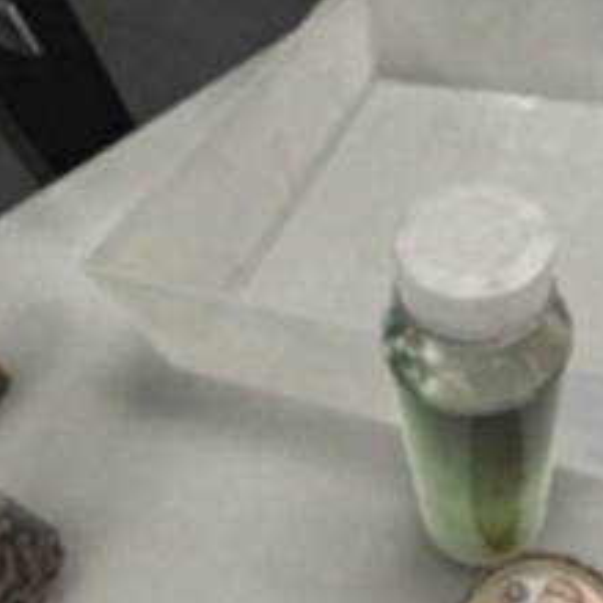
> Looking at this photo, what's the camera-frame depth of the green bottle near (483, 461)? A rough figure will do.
17cm
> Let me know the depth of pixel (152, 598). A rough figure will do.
29cm
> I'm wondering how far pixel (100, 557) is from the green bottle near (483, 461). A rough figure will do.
22cm
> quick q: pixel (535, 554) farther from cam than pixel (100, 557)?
no
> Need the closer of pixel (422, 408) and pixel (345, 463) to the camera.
pixel (422, 408)
